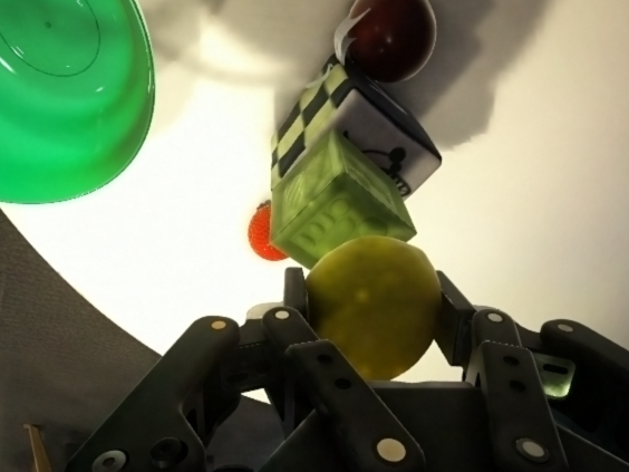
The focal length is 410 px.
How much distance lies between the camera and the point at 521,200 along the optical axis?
0.367 metres

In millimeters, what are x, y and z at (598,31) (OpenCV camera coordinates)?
(196, -141, 288)

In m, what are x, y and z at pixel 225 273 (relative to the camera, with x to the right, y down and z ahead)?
(-0.083, 0.036, 0.376)

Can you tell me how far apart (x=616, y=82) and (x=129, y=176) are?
374 mm

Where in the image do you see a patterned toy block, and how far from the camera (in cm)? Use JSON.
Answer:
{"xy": [371, 104], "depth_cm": 22.0}

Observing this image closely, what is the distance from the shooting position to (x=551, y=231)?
1.290 feet

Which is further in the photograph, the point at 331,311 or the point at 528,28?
the point at 528,28

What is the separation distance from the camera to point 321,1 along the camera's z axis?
0.841ft

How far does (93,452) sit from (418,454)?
5.8cm

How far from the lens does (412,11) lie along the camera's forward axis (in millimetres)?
225

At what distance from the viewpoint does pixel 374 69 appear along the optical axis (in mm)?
243

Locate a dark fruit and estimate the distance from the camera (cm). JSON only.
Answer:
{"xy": [403, 11], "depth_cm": 22.3}

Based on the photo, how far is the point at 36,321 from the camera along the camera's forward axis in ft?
4.455

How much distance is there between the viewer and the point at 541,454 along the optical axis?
71mm

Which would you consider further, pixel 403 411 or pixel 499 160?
pixel 499 160

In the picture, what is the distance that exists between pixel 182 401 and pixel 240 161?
0.245m

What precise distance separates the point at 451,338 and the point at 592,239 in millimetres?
352

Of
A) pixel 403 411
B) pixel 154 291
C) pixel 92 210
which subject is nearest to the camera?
pixel 403 411

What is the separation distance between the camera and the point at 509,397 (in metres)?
0.084
